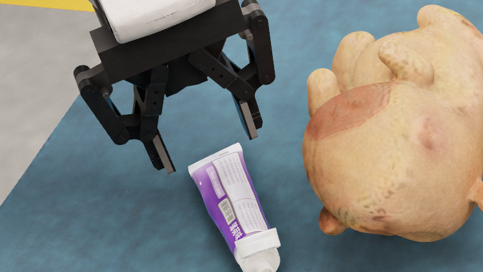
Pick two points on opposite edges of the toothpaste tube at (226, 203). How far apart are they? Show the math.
Physical span ≈ 4.1 cm
Opposite edges: (208, 212), (254, 190)
Span in the image = √((254 - 208)² + (212 - 190)²) = 51 px
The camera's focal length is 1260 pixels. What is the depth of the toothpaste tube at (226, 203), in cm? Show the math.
Depth = focal length · physical span / span in the image = 1260 · 4.1 / 51 = 101.3 cm
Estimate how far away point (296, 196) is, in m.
1.022
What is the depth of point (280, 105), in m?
1.109
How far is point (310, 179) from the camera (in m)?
0.877
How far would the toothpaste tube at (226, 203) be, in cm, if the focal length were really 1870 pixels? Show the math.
Depth = focal length · physical span / span in the image = 1870 · 4.1 / 51 = 150.3 cm
